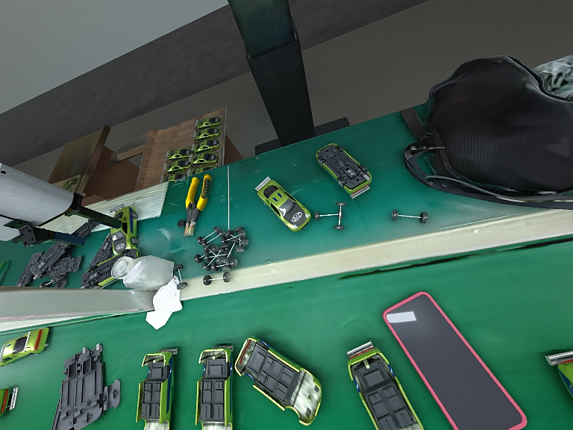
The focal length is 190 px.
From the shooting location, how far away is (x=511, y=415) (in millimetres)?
233

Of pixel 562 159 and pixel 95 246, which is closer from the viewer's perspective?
pixel 562 159

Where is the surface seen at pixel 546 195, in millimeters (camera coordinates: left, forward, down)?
(-404, 295, -31)

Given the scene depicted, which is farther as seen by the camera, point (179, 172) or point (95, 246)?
point (179, 172)

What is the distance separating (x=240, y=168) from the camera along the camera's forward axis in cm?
51.5

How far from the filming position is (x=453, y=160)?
0.342 metres

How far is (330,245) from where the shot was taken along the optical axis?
0.372m

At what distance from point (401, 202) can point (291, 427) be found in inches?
16.42

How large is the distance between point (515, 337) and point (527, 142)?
0.957 ft

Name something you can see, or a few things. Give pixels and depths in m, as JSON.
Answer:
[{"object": "phone", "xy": [410, 319], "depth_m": 0.295}, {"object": "green car shell", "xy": [150, 396], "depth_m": 0.330}, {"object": "black bag", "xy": [499, 119], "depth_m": 0.318}]

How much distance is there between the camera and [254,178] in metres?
0.490

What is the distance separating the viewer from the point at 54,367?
0.439 meters

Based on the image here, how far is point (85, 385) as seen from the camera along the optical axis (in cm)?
38.5

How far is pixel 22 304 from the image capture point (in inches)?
9.70

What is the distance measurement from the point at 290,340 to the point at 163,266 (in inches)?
12.25

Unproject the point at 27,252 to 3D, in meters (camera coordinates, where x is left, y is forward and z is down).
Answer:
(0.850, 0.622, 0.124)

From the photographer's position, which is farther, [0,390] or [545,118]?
[0,390]

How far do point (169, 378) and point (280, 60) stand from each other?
0.729m
